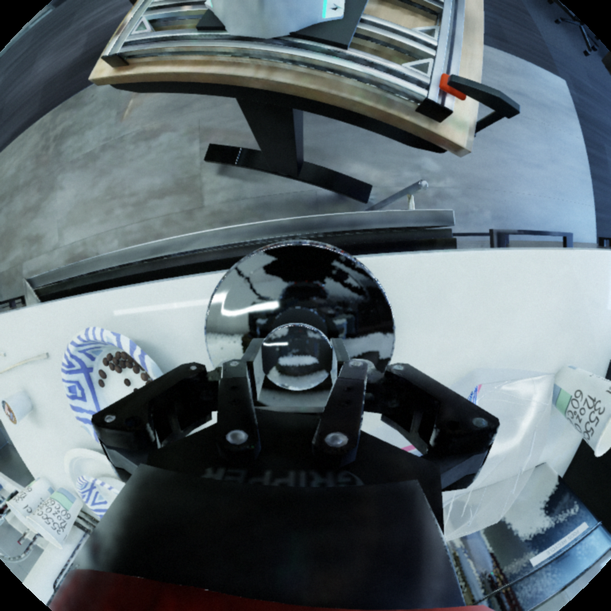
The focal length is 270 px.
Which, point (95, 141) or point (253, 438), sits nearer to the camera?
point (253, 438)

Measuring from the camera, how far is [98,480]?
23.5cm

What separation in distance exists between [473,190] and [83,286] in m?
1.353

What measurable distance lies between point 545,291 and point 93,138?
67.91 inches

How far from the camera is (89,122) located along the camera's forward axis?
0.884m

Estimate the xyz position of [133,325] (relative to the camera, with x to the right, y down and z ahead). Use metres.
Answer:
(-0.165, 0.019, 0.226)

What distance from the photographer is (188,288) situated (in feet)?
0.716

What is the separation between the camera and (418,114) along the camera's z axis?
10.54 inches

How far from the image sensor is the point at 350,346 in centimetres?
17.1

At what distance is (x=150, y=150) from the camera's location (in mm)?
946

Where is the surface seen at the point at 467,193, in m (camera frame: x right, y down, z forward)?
(0.716, -0.494, 0.993)

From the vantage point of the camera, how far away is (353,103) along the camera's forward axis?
27.3 cm

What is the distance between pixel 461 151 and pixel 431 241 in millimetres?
165

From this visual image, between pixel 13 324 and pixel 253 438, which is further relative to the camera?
pixel 13 324

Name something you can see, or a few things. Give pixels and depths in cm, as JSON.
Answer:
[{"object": "paper cup", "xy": [71, 503], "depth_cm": 27.7}, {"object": "coffee pod", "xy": [13, 408], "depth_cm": 21.3}]

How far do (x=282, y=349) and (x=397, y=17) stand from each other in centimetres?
48.0

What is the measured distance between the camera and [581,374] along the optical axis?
0.669ft
